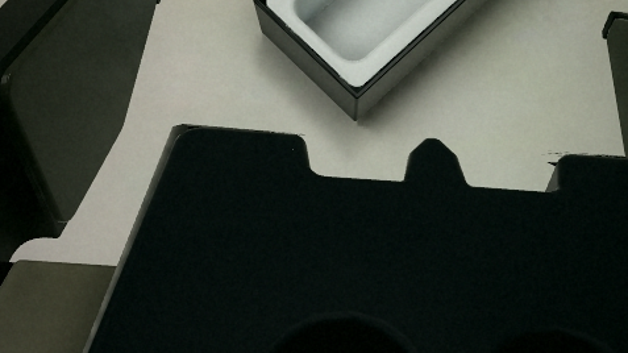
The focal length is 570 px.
- the spot at (x=464, y=7) separation from fingertips: 77 mm
